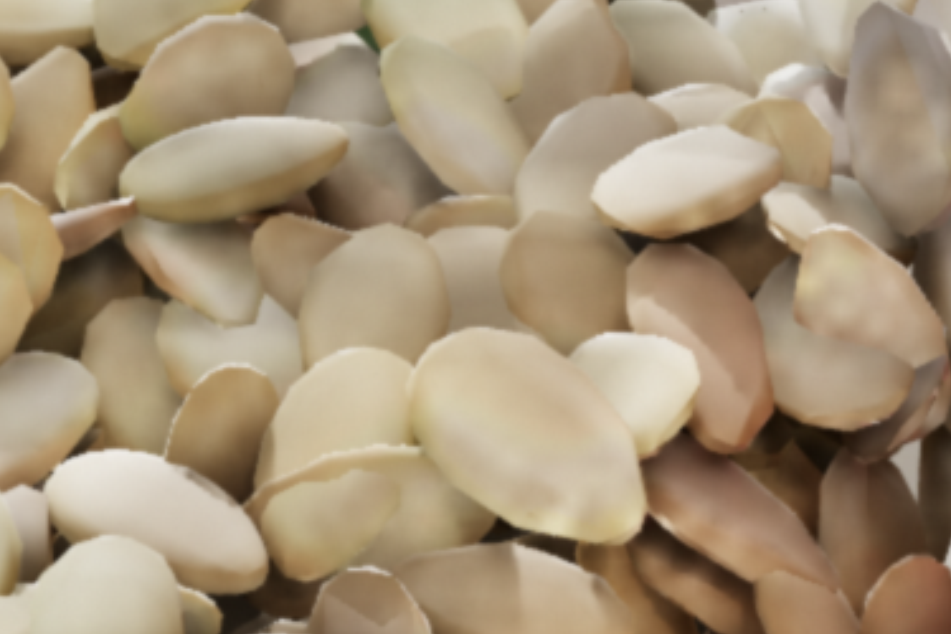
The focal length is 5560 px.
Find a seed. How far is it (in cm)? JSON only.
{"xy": [275, 150], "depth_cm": 41.5}
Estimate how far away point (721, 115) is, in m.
0.412
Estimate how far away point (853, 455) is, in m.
0.405
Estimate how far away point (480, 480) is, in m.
0.388
